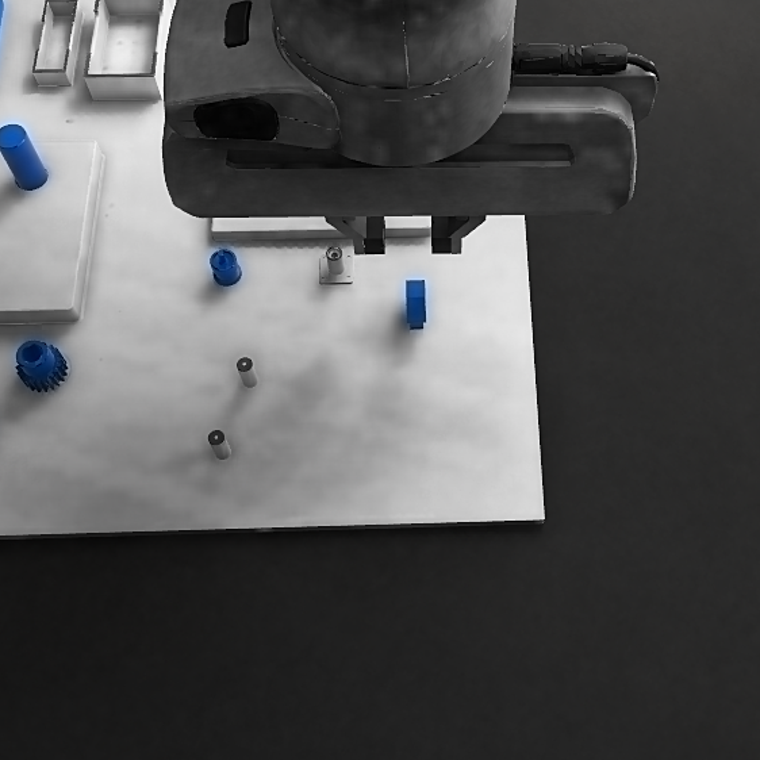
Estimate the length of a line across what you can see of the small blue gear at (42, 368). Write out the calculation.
Real size ≈ 2.6 cm
Edges: (24, 342), (54, 386)
Size in pixels = √((54 - 24)² + (386 - 342)²) = 53 px
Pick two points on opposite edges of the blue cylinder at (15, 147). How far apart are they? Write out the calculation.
Real size ≈ 3.9 cm
Edges: (4, 125), (37, 188)
Size in pixels = √((37 - 4)² + (188 - 125)²) = 71 px
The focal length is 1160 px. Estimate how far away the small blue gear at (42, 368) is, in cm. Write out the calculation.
Depth = focal length · real size / size in pixels = 1160 · 2.6 / 53 = 56.9 cm
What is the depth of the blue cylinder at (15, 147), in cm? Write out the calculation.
Depth = focal length · real size / size in pixels = 1160 · 3.9 / 71 = 63.7 cm
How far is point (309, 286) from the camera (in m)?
0.606
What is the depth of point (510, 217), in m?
0.630
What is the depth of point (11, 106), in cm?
65.5
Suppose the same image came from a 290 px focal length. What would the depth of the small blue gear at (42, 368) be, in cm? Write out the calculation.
Depth = focal length · real size / size in pixels = 290 · 2.6 / 53 = 14.2 cm
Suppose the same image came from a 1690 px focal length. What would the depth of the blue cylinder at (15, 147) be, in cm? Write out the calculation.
Depth = focal length · real size / size in pixels = 1690 · 3.9 / 71 = 92.8 cm
